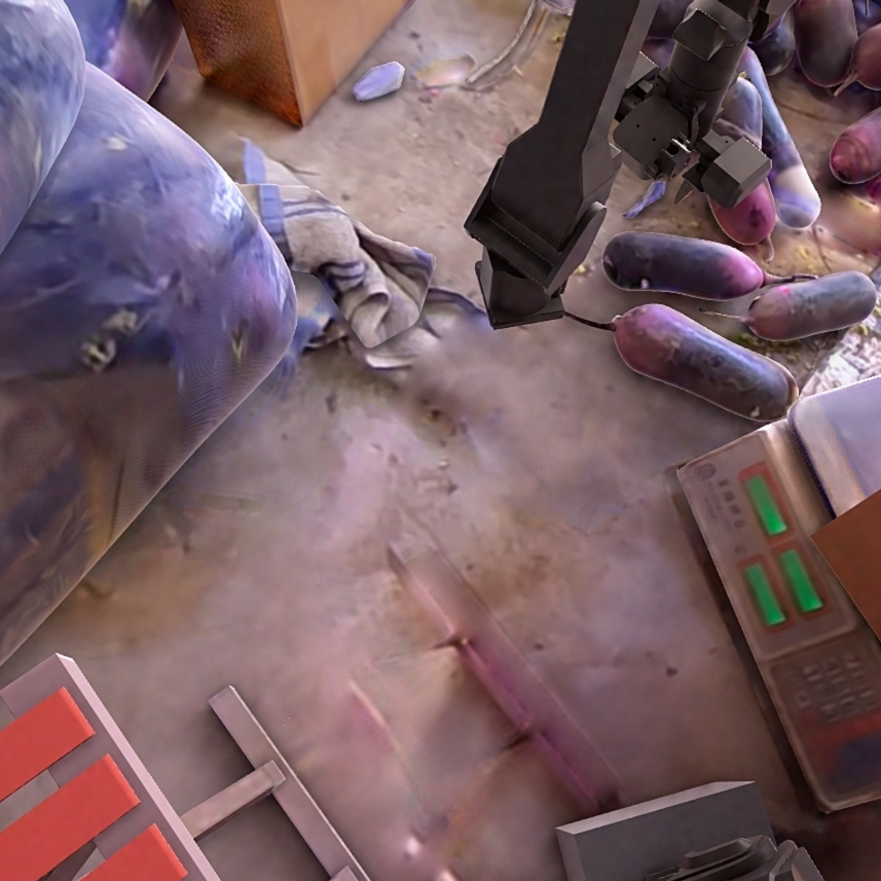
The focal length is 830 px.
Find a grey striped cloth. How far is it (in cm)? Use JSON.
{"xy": [345, 266], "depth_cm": 77.7}
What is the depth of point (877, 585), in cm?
63.0
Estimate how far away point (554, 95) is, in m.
0.549
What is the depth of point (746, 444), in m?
0.737
